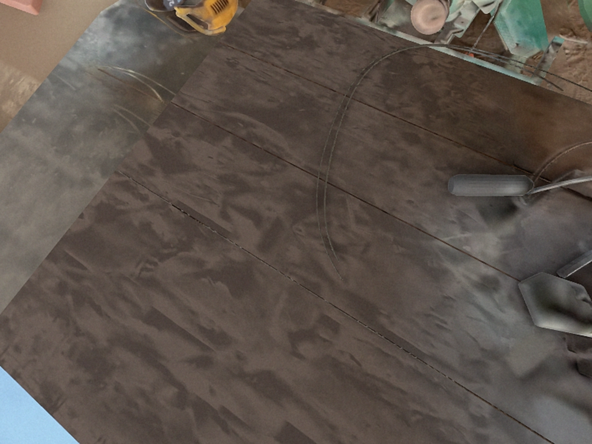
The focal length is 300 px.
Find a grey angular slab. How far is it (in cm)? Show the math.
Location: (556, 297)
Endpoints: (551, 329), (561, 278)
Span in pixels = sqrt((561 - 551)**2 + (329 - 278)**2) = 52 px
Actual span ~ 6.6 cm
Distance from the camera = focal length * actual span / span in pixels = 300 * 6.6 / 52 = 38.1 cm
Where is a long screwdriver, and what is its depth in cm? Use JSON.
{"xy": [463, 183], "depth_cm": 43.0}
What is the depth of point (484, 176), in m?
0.432
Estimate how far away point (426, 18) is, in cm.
142.3
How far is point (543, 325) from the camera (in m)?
0.380
